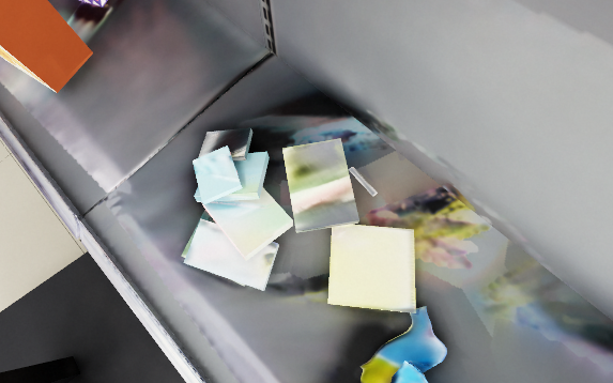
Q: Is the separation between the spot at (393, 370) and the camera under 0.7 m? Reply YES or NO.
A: YES
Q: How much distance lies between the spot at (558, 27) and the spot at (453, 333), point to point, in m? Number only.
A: 0.266
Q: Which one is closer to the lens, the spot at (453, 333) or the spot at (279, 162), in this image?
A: spot at (453, 333)
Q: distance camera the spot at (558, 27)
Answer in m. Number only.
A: 0.195
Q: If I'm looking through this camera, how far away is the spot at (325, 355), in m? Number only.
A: 0.337
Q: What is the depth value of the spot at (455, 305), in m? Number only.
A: 0.353
